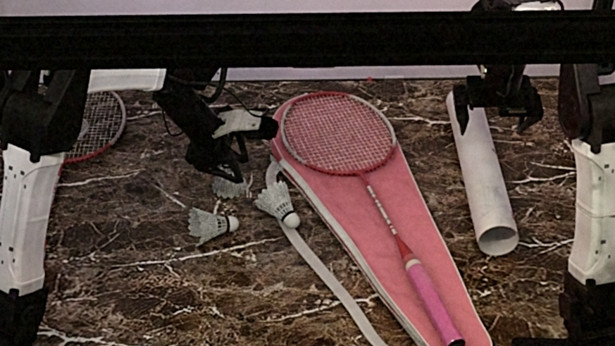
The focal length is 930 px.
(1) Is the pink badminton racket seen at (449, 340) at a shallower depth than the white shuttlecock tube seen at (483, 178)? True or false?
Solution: True.
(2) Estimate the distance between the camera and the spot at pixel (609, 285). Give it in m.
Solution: 1.22 m.
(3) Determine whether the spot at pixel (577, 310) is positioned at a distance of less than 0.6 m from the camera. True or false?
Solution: False.
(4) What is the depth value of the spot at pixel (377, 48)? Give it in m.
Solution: 0.68 m.
